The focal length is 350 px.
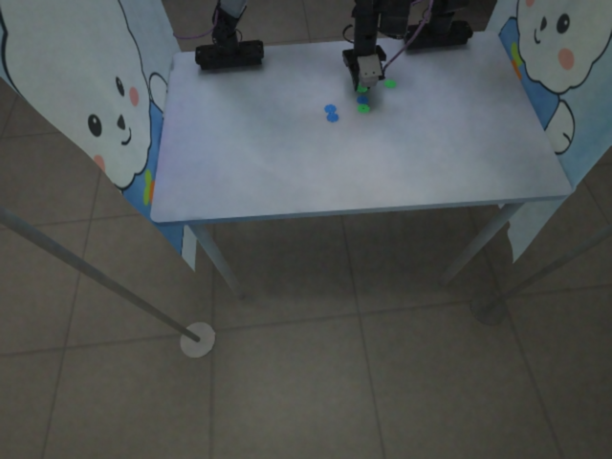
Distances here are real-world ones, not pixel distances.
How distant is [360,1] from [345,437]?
52.30 inches

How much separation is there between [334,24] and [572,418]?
2.438 m

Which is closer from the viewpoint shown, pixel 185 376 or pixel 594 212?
pixel 185 376

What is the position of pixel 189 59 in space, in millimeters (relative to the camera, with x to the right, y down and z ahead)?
(-361, -528, 1103)

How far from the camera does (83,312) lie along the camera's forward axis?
1.498 m

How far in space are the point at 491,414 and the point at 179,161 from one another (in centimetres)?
135.1

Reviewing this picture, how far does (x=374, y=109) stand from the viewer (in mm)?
981

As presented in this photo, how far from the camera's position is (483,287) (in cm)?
149.5

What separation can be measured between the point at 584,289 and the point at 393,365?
2.880 feet

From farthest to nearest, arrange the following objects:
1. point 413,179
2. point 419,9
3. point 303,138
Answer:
point 419,9, point 303,138, point 413,179

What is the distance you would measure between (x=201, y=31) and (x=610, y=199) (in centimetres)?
254.3

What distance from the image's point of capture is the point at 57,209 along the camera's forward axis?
5.716ft

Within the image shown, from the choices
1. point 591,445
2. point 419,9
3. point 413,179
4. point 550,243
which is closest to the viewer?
point 413,179

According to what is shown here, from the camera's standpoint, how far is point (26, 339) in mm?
1451

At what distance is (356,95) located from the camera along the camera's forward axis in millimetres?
1009

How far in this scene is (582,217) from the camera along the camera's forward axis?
64.34 inches

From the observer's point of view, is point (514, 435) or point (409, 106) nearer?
point (409, 106)

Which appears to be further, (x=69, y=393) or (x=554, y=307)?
(x=554, y=307)

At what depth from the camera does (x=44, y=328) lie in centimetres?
147.1

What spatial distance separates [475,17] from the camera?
234.9 cm

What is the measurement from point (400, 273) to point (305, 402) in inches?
25.54

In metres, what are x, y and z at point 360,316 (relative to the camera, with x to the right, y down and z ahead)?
(0.226, 0.355, 1.455)

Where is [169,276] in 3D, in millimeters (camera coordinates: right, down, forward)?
(-600, 208, 1560)
